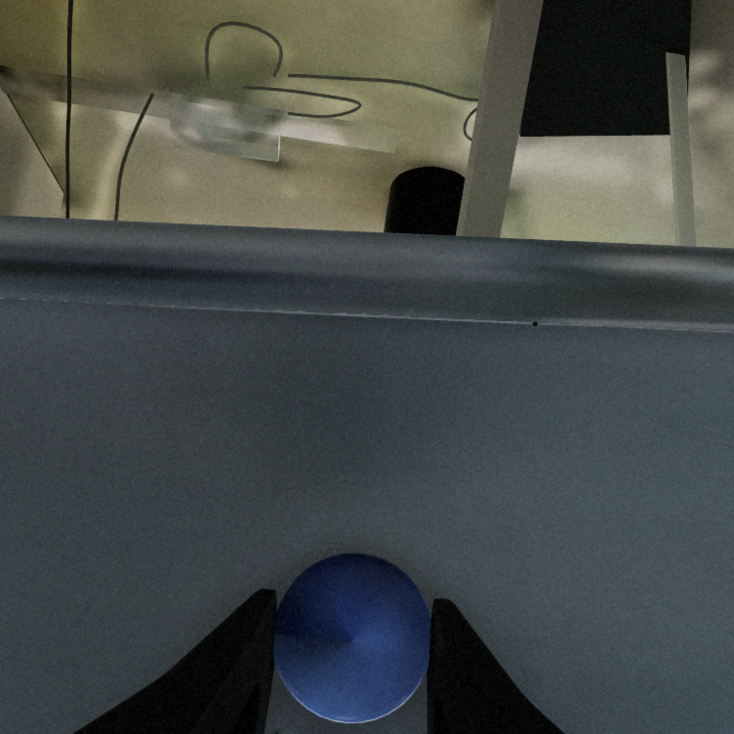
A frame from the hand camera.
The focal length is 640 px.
**Which is closer to the camera if you compare the point at 453,269 and the blue magnet at 344,634?**
the blue magnet at 344,634

**Is the point at 203,265 more than 6.4 centimetres from where the picture was taken? Return a boolean.**
true

**What's the straight distance from the blue magnet at 344,634 over to the point at 203,265 in cm? A rough figure will do.**
about 8 centimetres

**camera to the point at 616,263 distance pls
[cm] A rough figure will do.**
about 14 centimetres

**Please give distance of the point at 71,412 from the point at 453,269. [cm] A rough figure will do.**
about 9 centimetres

